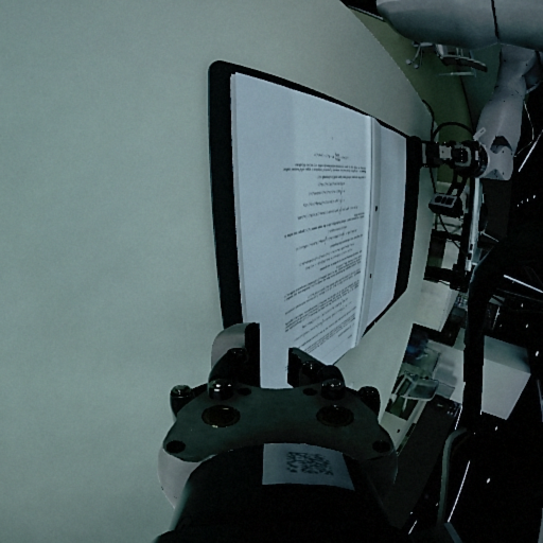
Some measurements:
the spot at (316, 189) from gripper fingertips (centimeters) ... 13.9
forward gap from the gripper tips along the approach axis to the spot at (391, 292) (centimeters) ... 28.9
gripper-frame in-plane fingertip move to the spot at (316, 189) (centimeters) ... 3.7 right, then 12.5 up
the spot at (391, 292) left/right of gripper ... right
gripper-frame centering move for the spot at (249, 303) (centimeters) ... 1.7 left, then 3.5 up
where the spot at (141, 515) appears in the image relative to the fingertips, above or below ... below
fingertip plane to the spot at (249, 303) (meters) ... 0.012
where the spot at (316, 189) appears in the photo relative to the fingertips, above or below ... above
